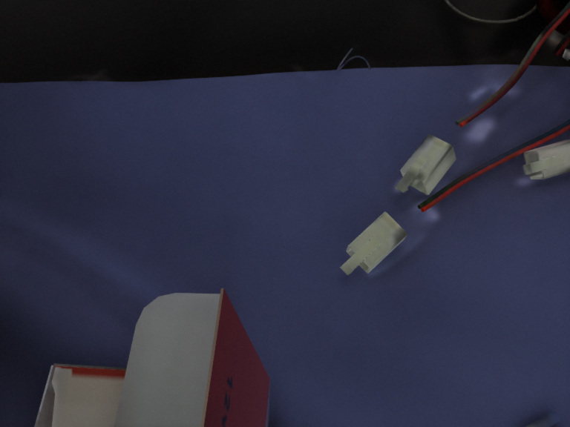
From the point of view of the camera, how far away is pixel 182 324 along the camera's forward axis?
107mm

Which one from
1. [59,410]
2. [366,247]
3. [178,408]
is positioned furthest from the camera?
[366,247]

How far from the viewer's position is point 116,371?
0.154 m

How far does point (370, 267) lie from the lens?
206mm

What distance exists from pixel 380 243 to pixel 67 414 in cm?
10.7

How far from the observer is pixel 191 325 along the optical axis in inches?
4.20

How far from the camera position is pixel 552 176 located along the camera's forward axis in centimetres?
22.9

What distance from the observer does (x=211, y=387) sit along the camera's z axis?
102mm

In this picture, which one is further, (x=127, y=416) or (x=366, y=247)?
(x=366, y=247)

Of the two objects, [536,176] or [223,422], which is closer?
[223,422]

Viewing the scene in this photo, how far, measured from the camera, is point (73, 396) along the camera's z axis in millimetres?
150

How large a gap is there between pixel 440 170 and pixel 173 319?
0.144 m

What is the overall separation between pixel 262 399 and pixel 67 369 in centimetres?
4.9

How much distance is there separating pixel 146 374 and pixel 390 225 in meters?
0.123

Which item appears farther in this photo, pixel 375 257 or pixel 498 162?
pixel 498 162

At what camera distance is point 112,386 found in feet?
0.498

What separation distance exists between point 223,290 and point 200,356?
0.039 ft

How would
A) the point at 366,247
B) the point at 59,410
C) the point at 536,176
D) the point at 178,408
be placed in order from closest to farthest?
the point at 178,408 → the point at 59,410 → the point at 366,247 → the point at 536,176

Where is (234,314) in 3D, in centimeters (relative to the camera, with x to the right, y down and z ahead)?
(-0.9, 1.9, 11.7)

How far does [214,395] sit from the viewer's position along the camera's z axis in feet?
0.339

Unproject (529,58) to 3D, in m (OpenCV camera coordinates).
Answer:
(0.096, -0.060, 0.247)

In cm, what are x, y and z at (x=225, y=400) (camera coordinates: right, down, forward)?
(-1.0, 3.3, 11.1)
